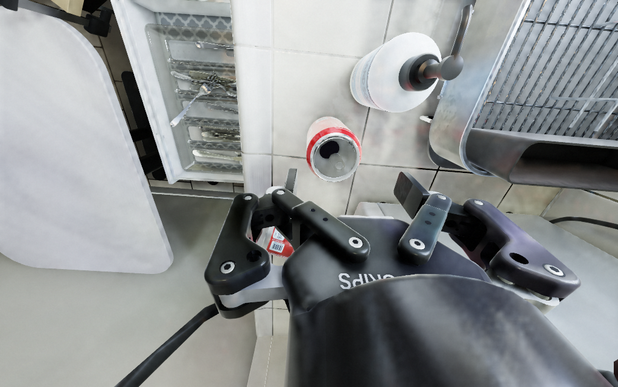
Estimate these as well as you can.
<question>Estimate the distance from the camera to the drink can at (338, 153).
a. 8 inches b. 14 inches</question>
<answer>a. 8 inches</answer>
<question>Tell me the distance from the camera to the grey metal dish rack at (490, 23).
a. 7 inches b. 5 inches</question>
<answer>a. 7 inches</answer>
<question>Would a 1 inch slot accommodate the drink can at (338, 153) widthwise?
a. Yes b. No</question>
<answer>b. No</answer>
